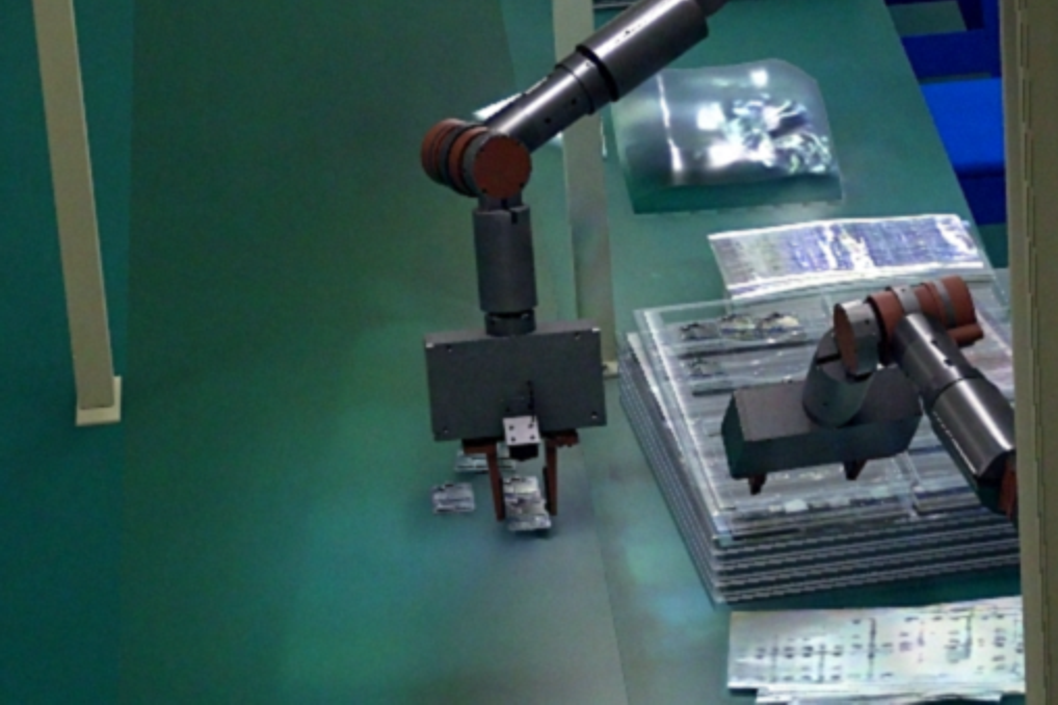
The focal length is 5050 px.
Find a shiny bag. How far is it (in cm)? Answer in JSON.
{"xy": [674, 152], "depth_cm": 489.2}
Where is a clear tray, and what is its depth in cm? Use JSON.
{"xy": [782, 533], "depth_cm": 401.9}
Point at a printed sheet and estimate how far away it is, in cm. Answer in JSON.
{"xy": [942, 633], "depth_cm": 396.0}
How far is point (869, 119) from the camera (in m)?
5.08
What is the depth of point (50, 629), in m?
4.08
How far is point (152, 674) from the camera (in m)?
3.99
